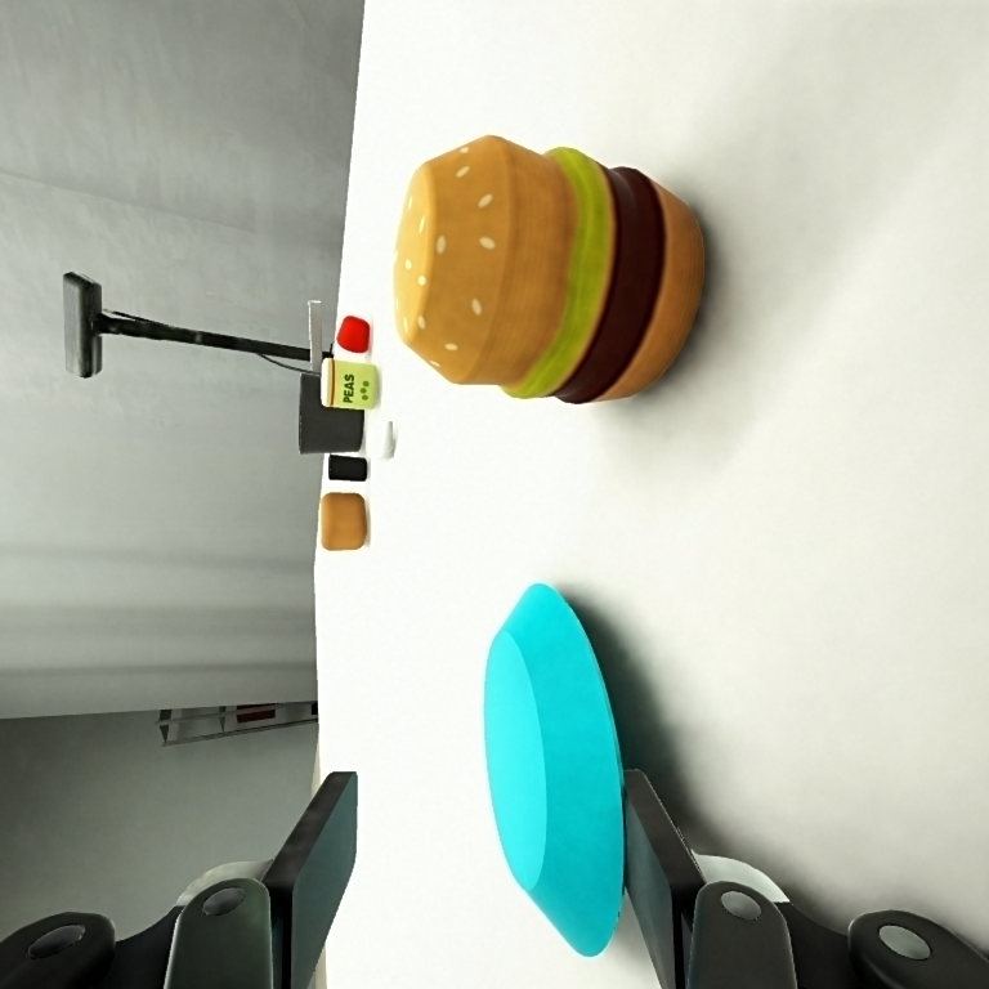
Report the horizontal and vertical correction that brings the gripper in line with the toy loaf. Left by 163 millimetres, up by 61 millimetres.
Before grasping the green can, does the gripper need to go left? Yes.
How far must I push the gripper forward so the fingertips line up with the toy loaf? 392 millimetres.
